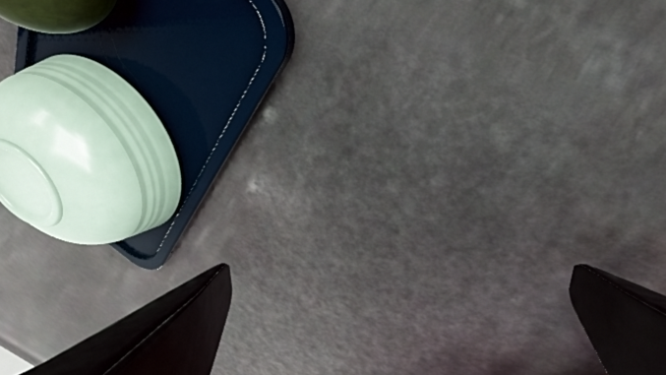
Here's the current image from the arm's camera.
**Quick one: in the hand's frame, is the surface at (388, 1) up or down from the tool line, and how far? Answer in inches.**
Up by 3.0 in.

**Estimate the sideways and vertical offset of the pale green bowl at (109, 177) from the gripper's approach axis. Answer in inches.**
Left by 6.2 in, down by 0.7 in.

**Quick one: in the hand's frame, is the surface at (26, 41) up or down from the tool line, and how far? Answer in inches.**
Up by 2.3 in.

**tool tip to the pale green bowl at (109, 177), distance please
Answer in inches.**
About 8.0 in.

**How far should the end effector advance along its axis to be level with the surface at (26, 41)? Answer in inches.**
About 7.2 in.

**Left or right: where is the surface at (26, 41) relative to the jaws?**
Left.

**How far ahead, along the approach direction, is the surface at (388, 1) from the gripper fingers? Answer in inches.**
About 4.5 in.

